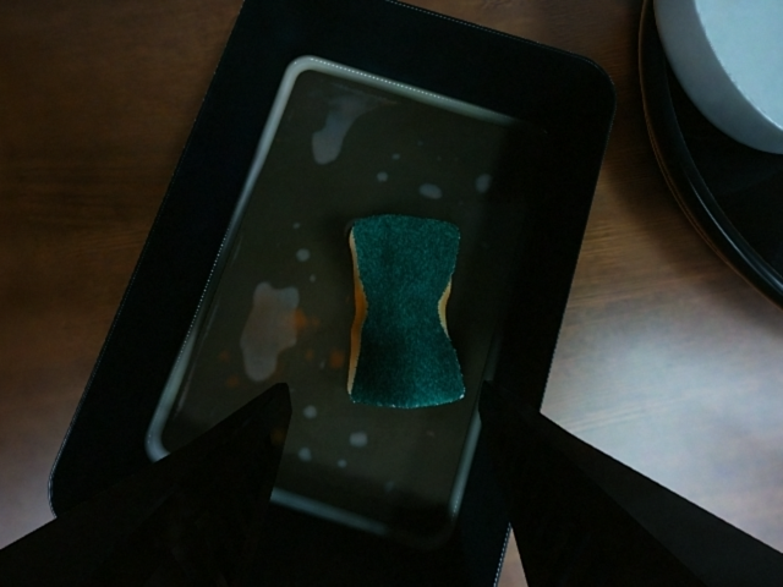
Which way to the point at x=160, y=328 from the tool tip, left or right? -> left
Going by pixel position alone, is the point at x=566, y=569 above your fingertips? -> No
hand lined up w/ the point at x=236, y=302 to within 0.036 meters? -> No
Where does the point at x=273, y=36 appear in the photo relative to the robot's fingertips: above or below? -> Above
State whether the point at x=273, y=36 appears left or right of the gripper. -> left
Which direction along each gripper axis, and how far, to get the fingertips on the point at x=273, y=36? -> 0.060 meters left / 0.145 meters up / 0.115 meters forward
